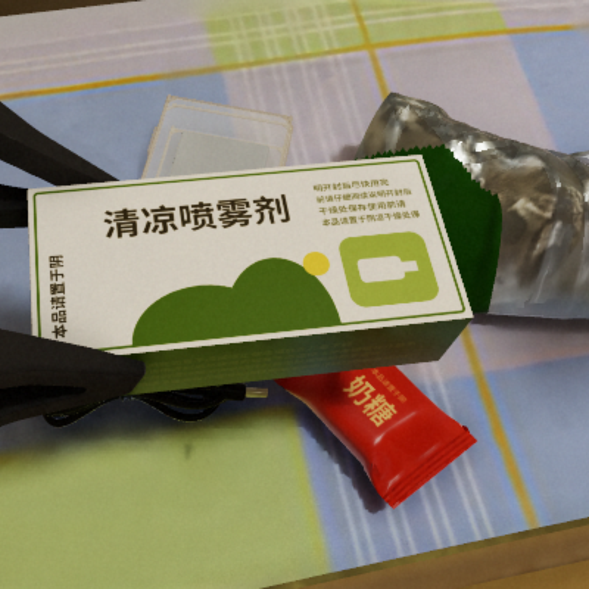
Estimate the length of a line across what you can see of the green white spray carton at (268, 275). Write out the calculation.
Actual size ≈ 11.4 cm
Edge pixels: (31, 296), (454, 259)
Apparent size = √((454 - 31)² + (296 - 259)²) = 425 px
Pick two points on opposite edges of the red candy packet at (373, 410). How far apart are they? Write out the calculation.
Actual size ≈ 3.4 cm
Edge pixels: (340, 441), (409, 378)
Apparent size = √((409 - 340)² + (441 - 378)²) = 93 px
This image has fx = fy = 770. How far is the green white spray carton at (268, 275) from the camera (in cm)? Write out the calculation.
Distance = focal length × actual size / apparent size = 770 × 11.4 / 425 = 20.7 cm
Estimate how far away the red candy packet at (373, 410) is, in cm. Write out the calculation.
Distance = focal length × actual size / apparent size = 770 × 3.4 / 93 = 28.2 cm
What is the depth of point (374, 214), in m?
0.22
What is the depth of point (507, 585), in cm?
25.9
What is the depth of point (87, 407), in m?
0.29
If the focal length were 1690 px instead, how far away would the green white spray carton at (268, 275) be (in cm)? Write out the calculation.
Distance = focal length × actual size / apparent size = 1690 × 11.4 / 425 = 45.3 cm
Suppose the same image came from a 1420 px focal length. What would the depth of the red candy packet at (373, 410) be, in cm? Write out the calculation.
Distance = focal length × actual size / apparent size = 1420 × 3.4 / 93 = 51.9 cm
